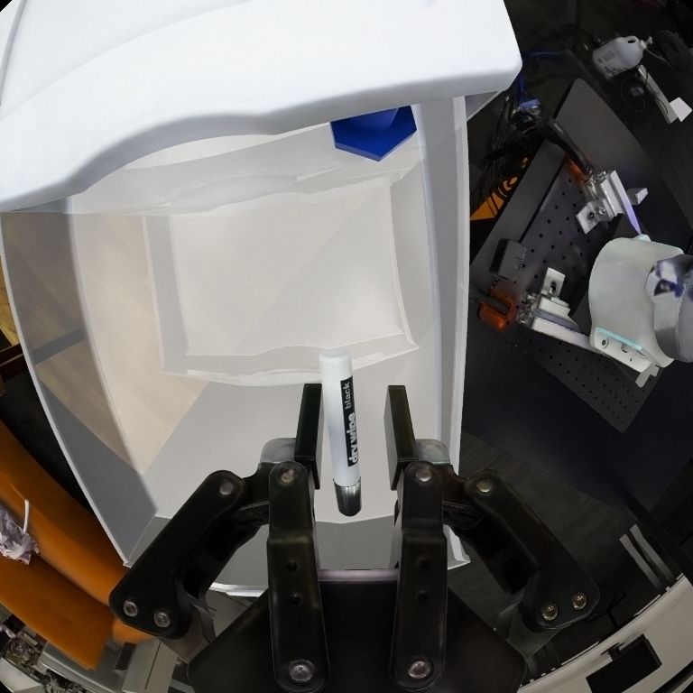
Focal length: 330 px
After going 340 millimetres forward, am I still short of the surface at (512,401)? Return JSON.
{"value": false}
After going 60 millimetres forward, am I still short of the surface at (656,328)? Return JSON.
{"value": true}
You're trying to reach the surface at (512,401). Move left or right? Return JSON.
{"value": "right"}
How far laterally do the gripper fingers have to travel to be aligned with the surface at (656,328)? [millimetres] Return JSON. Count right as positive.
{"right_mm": 329}
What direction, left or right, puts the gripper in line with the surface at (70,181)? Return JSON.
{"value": "left"}
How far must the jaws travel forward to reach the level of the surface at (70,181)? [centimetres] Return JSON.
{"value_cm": 1.2}
